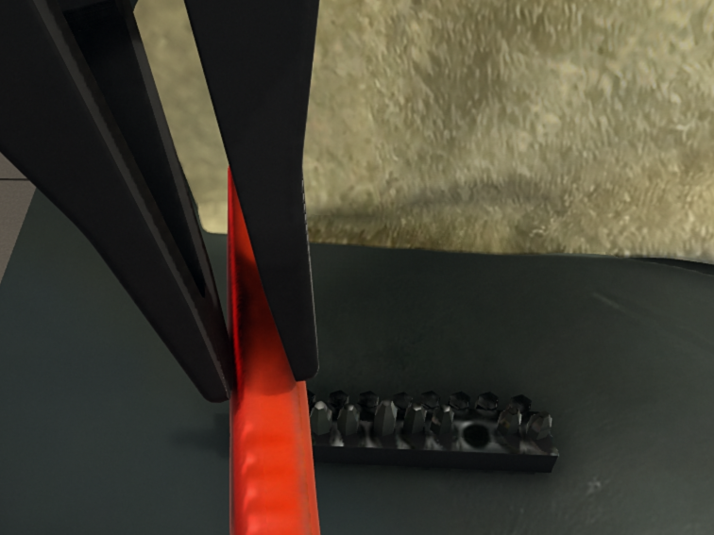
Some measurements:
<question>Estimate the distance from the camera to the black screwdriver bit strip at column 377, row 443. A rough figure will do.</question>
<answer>Around 9 in.</answer>
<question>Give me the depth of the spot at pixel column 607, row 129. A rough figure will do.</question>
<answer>Around 11 in.</answer>
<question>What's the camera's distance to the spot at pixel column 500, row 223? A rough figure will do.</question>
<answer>Around 11 in.</answer>
